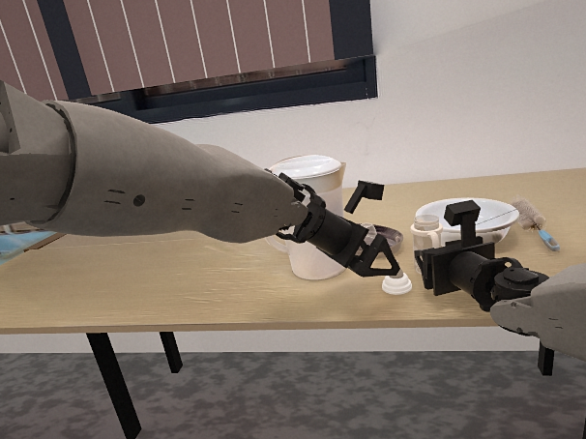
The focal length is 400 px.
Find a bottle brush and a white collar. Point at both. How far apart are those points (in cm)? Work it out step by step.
Bottle brush: pixel (527, 211), depth ≈ 86.0 cm
White collar: pixel (405, 283), depth ≈ 68.2 cm
Offset in the image plane ≈ 33.5 cm
Depth offset = 86.0 − 68.2 = 17.8 cm
Straight-line distance = √(offset in the image plane² + depth offset²) = √(33.5² + 17.8²) = 37.9 cm
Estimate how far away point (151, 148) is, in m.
0.322
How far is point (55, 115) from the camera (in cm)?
27.7
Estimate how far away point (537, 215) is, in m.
0.828
